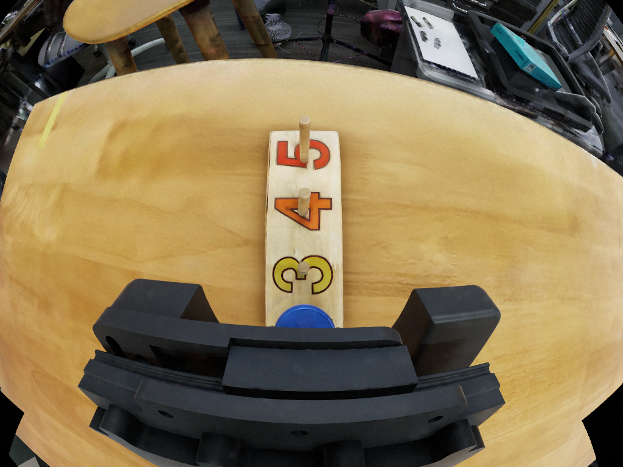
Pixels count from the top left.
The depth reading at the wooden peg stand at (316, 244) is 7.1 inches.
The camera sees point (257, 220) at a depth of 7.6 inches.
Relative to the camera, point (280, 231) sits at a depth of 7.1 inches.
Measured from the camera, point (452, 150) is 8.2 inches away.
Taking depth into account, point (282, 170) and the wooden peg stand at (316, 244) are 2.4 inches apart.
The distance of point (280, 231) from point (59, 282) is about 9.9 inches.
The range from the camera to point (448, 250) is 7.6 inches.
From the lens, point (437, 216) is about 7.8 inches away.
